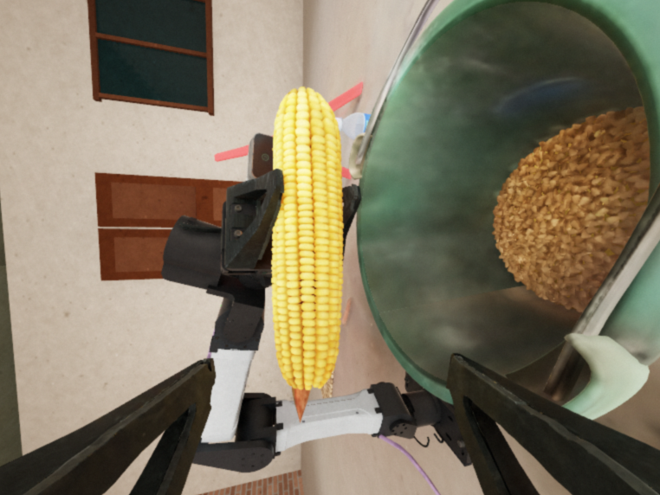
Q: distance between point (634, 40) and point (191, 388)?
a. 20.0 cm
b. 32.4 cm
a
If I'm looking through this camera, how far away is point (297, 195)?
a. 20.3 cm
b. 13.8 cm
b
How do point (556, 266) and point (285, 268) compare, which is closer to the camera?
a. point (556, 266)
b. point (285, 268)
b
